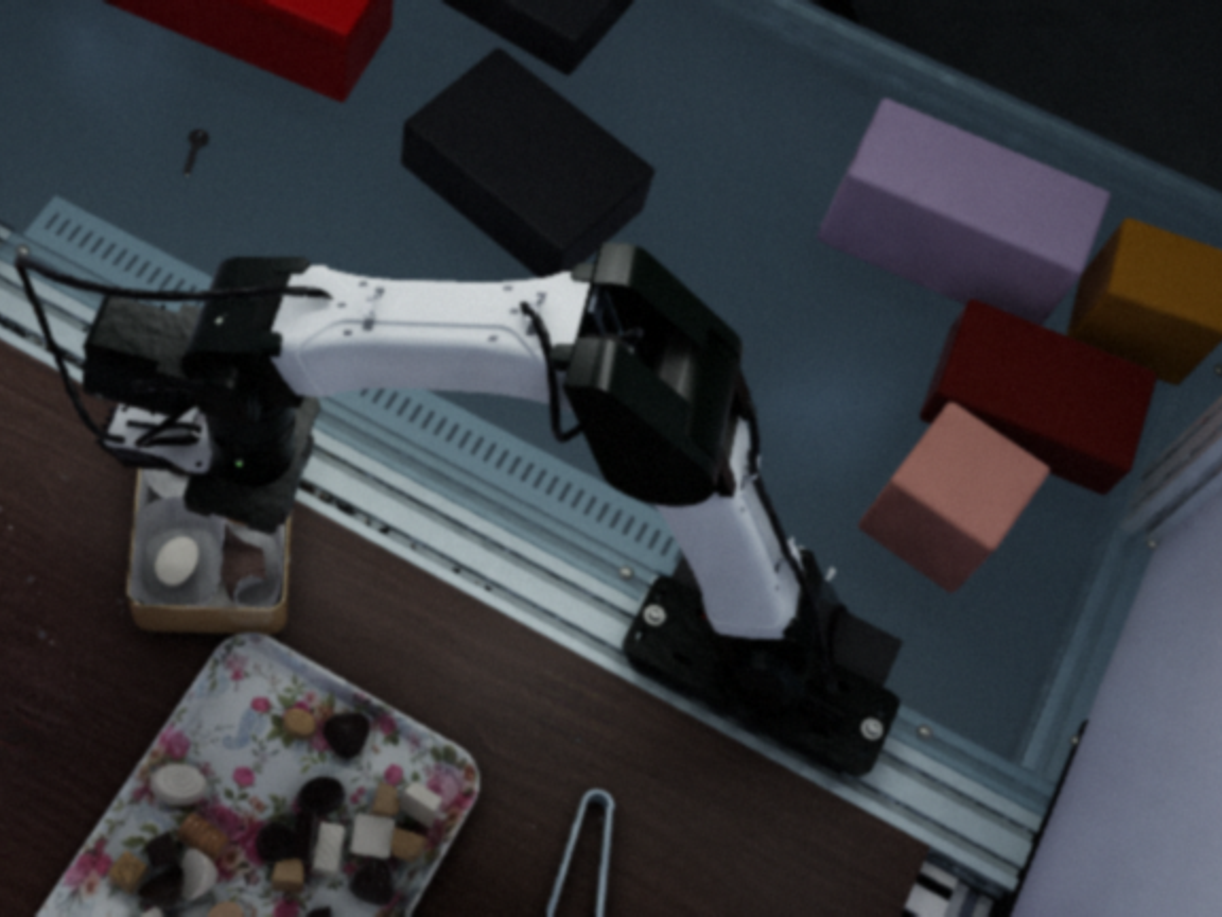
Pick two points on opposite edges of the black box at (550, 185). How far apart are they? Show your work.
Actual size ≈ 18.9 cm
Edge pixels: (439, 93), (612, 237)
Apparent size = sqrt((612 - 439)^2 + (237 - 93)^2) = 225 px
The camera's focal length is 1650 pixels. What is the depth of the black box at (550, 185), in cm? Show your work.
Distance = focal length * actual size / apparent size = 1650 * 18.9 / 225 = 138.6 cm
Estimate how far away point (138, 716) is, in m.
1.20
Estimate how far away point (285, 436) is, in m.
1.05
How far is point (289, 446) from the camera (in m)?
1.07
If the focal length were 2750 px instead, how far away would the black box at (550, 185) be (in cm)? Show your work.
Distance = focal length * actual size / apparent size = 2750 * 18.9 / 225 = 231.0 cm
